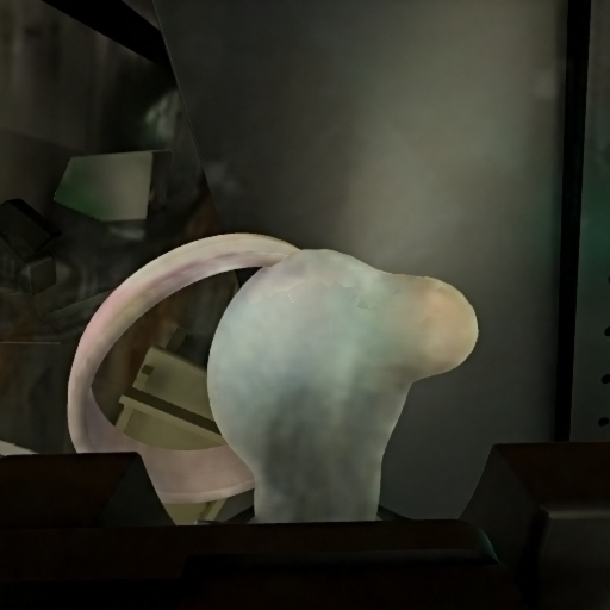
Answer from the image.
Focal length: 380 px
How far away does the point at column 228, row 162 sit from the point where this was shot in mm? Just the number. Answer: 158
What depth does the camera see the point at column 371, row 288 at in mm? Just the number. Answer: 83
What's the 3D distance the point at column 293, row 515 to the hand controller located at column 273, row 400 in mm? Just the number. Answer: 36
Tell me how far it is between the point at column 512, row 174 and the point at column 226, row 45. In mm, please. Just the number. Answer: 124
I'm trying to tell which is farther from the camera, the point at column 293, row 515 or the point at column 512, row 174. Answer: point at column 512, row 174
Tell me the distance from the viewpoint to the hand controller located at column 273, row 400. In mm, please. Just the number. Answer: 84
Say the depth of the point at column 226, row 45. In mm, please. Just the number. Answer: 143
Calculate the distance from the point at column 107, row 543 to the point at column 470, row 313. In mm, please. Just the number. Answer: 72
